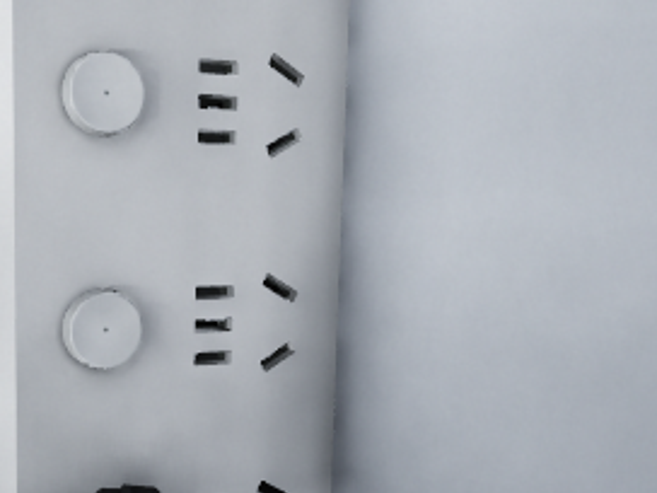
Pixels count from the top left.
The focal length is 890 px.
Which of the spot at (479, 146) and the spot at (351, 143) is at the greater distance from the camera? The spot at (351, 143)
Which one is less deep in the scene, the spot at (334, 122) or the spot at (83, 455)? The spot at (83, 455)
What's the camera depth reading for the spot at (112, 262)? 6.2 inches
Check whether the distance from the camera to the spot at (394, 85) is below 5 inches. Nope
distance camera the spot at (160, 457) 6.5 inches
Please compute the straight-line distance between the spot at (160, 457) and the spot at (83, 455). 0.6 inches
